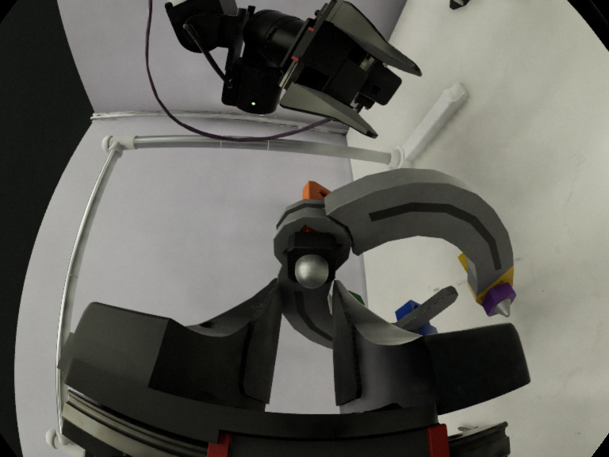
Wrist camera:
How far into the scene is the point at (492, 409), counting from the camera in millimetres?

176

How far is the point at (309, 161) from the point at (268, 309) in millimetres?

671

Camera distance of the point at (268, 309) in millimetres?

98

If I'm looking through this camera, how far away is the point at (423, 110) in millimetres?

374

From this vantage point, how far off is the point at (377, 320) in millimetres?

82

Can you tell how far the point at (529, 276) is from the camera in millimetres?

178

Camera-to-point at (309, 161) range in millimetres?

728

